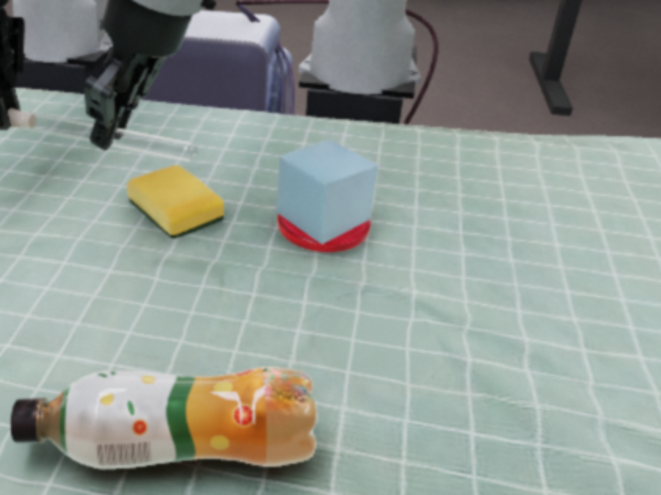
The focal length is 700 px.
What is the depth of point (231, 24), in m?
1.205
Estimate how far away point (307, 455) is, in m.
0.470
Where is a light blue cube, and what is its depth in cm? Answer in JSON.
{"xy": [337, 188], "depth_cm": 67.3}
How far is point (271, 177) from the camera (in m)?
0.829
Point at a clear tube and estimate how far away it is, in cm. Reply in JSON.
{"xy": [138, 140], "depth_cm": 69.7}
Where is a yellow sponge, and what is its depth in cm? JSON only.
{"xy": [176, 209], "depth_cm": 71.6}
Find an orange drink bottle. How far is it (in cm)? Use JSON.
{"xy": [110, 436], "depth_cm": 45.6}
